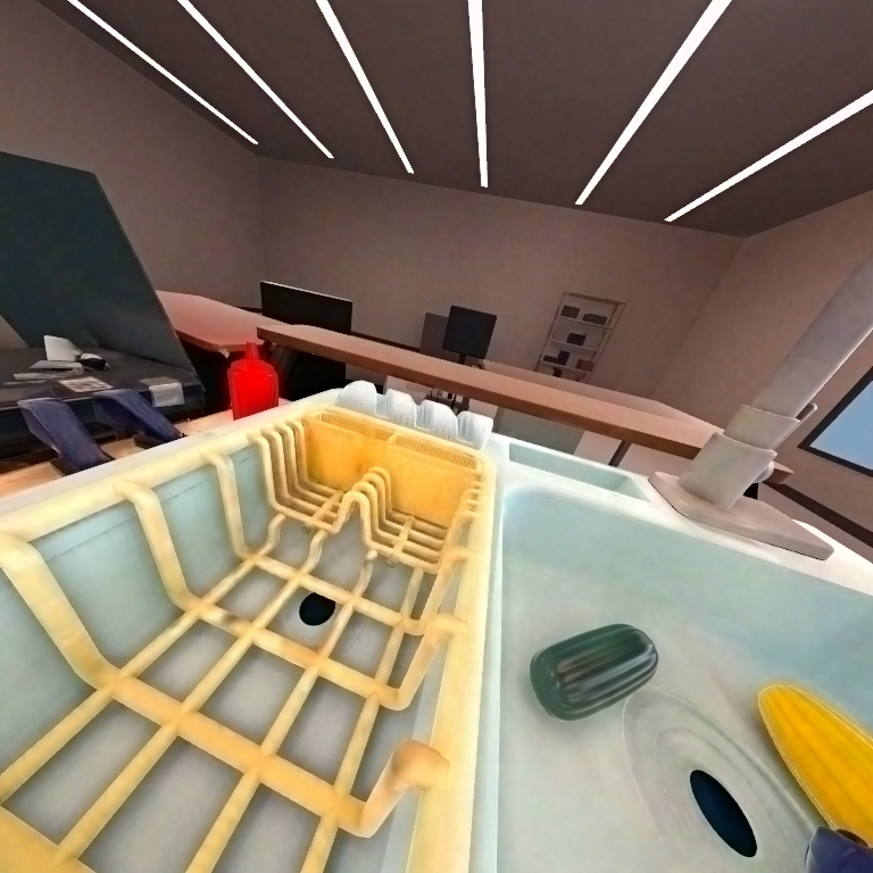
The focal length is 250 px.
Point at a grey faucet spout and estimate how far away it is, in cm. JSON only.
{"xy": [768, 425], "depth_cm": 14.3}
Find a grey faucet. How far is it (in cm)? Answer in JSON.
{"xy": [741, 516], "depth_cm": 15.6}
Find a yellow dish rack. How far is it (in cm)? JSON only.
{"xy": [376, 464], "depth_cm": 15.1}
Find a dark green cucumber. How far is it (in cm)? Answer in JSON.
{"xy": [590, 686], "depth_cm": 9.9}
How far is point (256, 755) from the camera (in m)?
0.07
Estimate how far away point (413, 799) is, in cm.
6.2
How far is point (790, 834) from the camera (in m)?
0.09
